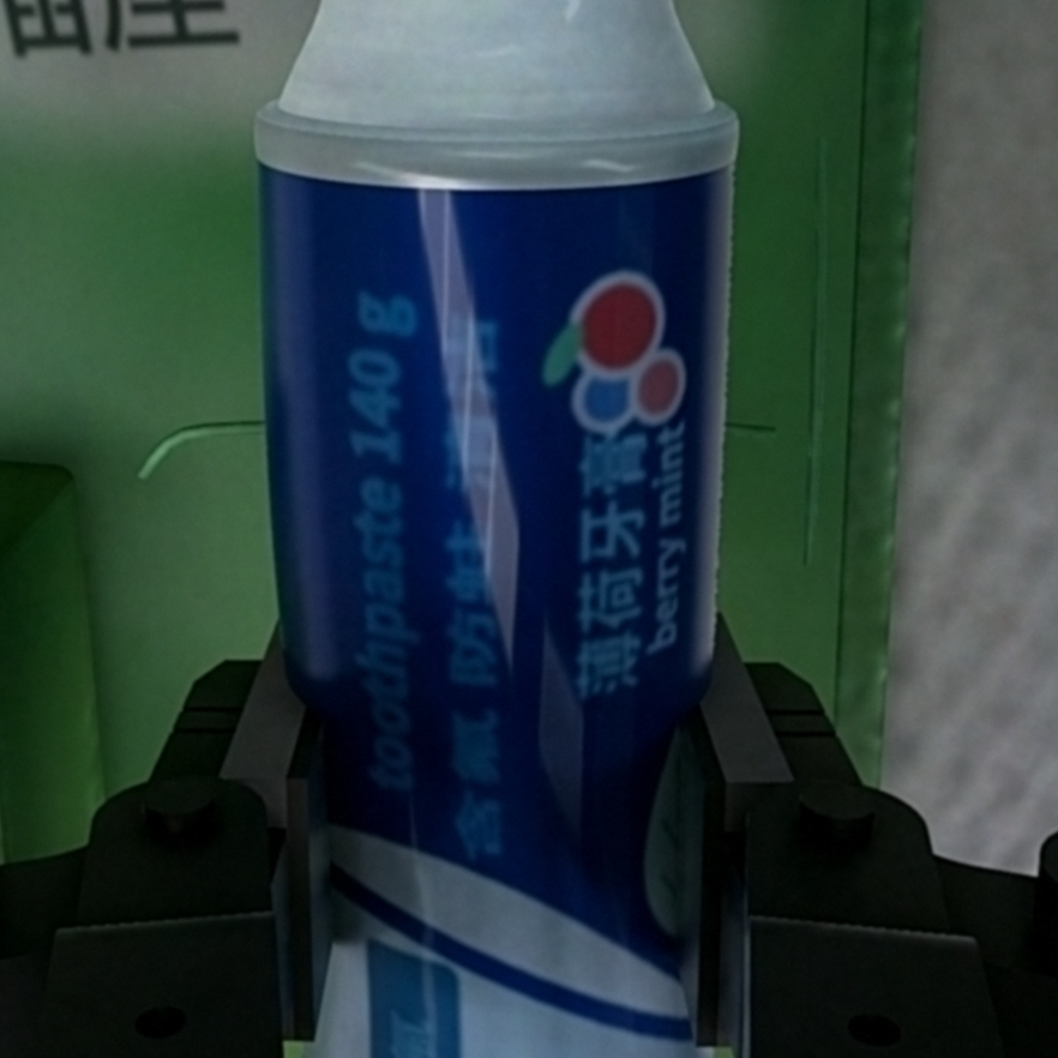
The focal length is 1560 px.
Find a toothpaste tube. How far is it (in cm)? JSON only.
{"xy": [494, 5], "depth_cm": 10.8}
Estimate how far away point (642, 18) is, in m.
0.112
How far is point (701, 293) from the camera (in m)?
0.115
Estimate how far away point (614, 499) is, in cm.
11.4
